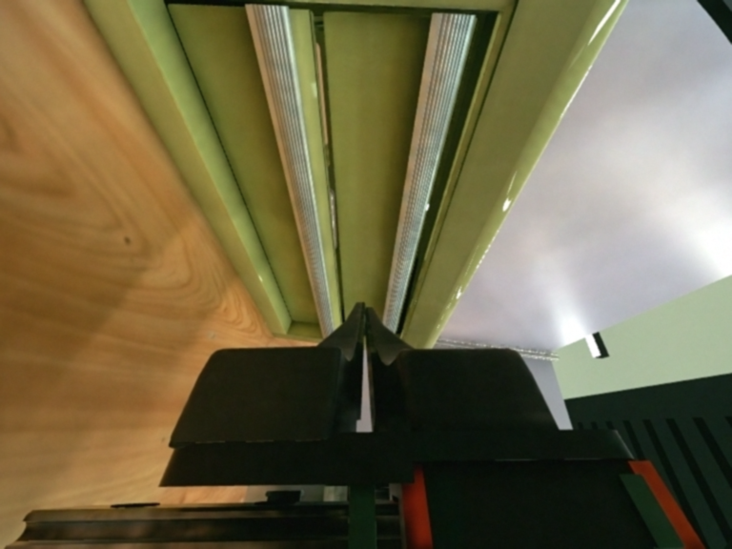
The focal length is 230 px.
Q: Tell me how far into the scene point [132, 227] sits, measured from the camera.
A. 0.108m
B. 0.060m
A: A
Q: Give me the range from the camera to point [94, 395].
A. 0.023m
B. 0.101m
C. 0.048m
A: B
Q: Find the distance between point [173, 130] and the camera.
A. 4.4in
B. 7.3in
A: A
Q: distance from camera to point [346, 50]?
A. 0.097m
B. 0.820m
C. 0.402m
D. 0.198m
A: A
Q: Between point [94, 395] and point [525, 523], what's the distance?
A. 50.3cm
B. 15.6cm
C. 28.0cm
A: B
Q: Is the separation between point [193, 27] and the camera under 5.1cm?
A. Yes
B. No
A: B
